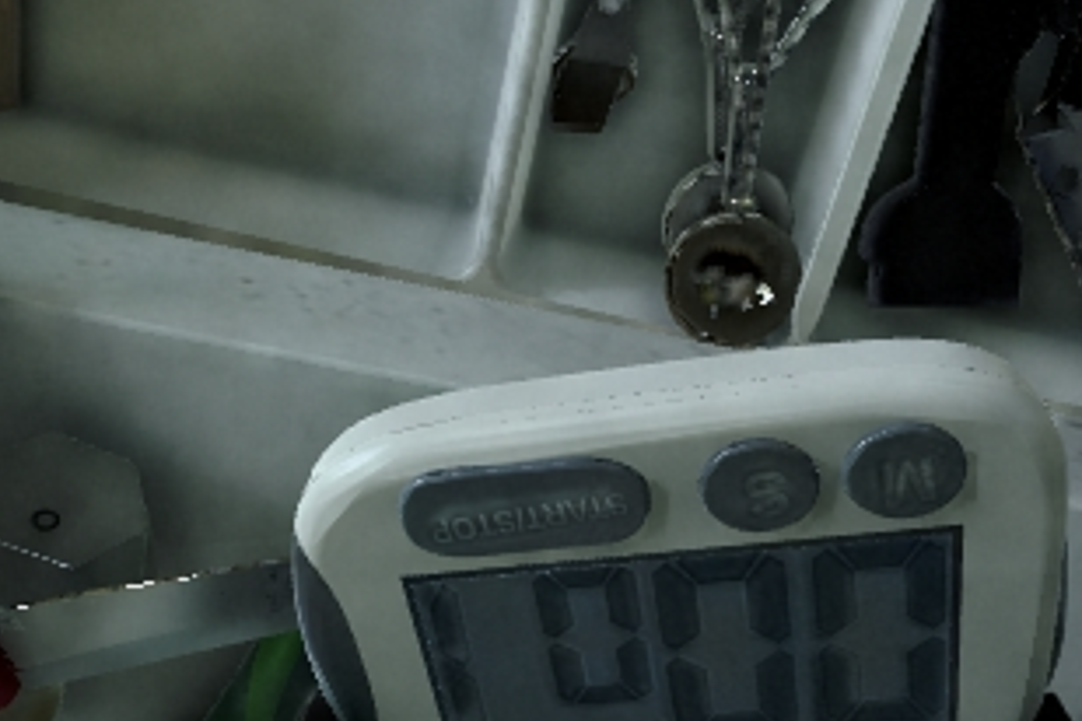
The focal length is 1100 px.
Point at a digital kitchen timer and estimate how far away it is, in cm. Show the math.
Pixel: (765, 638)
Edges: (298, 607), (1067, 552)
Span in pixels = √((1067 − 298)² + (607 − 552)²) = 771 px
Physical span ≈ 8.6 cm
Distance from the camera = focal length × physical span / span in pixels = 1100 × 8.6 / 771 = 12.3 cm
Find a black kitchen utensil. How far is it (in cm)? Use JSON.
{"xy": [604, 78], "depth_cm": 33.7}
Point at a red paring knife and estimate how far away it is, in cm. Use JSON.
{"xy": [68, 645], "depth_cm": 14.7}
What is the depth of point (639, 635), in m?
0.13
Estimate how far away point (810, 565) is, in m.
0.12
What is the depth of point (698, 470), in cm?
11.6
